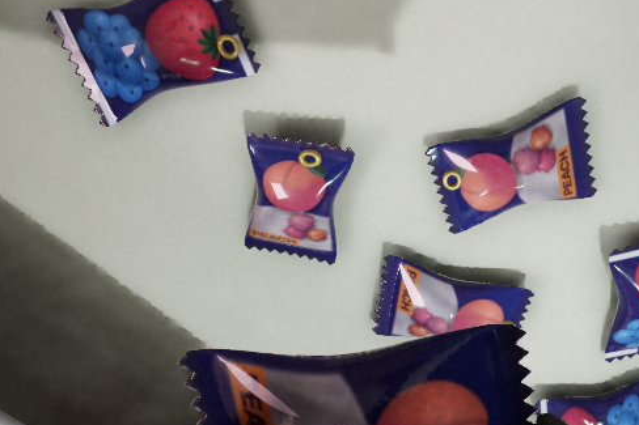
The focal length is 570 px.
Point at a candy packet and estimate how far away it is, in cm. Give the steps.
Pixel: (182, 49)
Edges: (76, 70), (233, 13)
Span in the image = sqrt((233 - 76)^2 + (70 - 13)^2) = 167 px
Real span: about 5.7 cm
Distance from the camera = focal length * real span / span in the image = 570 * 5.7 / 167 = 19.5 cm
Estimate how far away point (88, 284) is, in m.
0.229
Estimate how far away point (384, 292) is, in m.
0.224
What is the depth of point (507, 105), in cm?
20.2
